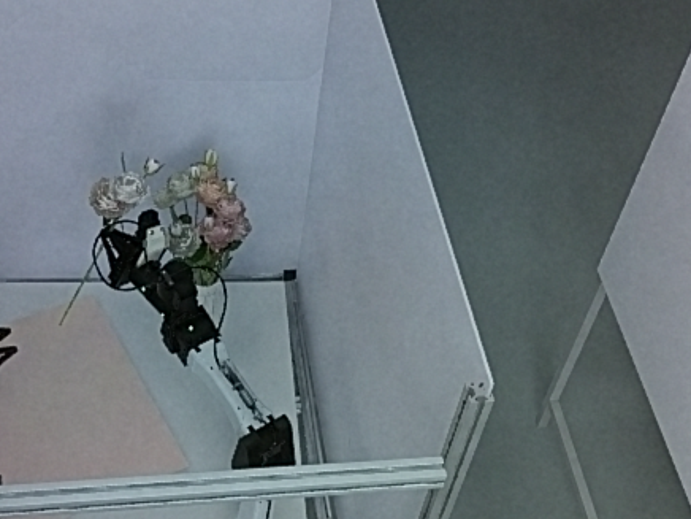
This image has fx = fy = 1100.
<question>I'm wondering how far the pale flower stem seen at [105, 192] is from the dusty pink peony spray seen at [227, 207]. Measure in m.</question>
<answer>0.36m</answer>
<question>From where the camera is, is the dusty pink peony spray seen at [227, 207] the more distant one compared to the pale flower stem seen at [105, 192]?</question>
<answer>yes</answer>
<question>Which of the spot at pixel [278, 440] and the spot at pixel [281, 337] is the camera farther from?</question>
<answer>the spot at pixel [281, 337]</answer>
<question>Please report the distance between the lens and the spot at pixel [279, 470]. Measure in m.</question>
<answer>1.39m</answer>
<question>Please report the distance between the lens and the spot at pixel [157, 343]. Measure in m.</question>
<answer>2.50m</answer>
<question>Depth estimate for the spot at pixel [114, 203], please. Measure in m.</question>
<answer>1.85m</answer>
